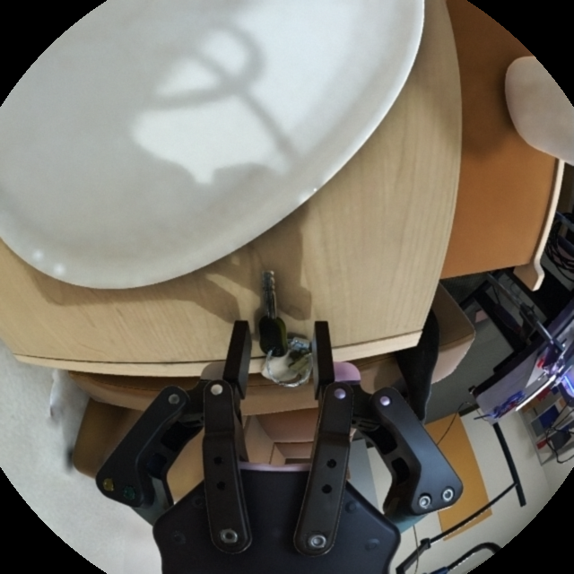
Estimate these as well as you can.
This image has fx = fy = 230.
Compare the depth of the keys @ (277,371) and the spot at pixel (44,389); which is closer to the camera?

the keys @ (277,371)

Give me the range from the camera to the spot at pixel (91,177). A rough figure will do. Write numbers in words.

seven centimetres

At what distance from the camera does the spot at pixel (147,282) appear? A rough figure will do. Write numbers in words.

nine centimetres

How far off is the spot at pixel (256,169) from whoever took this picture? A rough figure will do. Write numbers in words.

eight centimetres

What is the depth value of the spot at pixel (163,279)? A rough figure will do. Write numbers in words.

nine centimetres

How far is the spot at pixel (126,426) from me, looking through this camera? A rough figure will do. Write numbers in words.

twenty-nine centimetres

